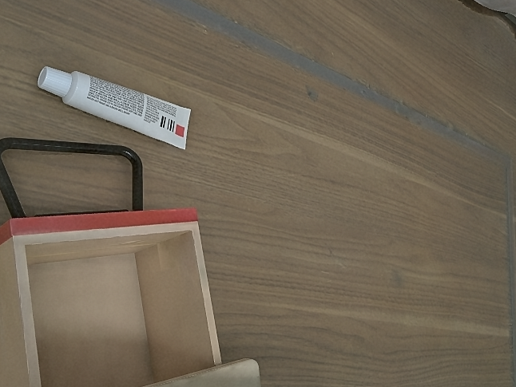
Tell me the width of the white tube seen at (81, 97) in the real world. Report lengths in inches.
That'd be about 1.2 in.
